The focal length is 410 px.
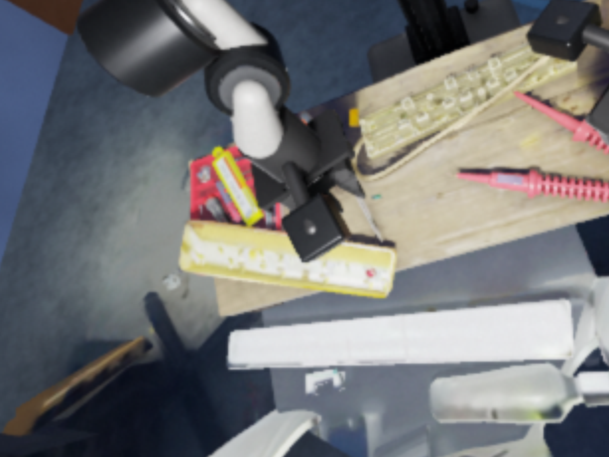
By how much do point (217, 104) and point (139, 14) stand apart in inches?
2.85

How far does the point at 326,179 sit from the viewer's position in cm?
38.5

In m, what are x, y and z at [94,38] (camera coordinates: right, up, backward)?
(-0.116, 0.113, -0.266)

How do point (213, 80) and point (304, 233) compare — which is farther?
point (304, 233)

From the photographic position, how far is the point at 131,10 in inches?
10.03

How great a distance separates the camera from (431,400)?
454 mm

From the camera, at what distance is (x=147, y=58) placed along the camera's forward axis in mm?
268

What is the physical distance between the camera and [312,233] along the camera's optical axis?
13.14 inches

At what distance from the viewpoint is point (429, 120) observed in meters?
0.476

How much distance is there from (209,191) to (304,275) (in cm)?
21.2

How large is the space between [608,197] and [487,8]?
917 millimetres

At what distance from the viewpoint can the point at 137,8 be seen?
0.253 meters

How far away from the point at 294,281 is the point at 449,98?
300mm

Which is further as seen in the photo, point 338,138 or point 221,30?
point 338,138

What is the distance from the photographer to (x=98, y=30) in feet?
0.866

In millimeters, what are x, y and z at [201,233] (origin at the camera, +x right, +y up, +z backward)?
(-124, -1, -610)

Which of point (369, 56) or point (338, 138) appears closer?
point (338, 138)

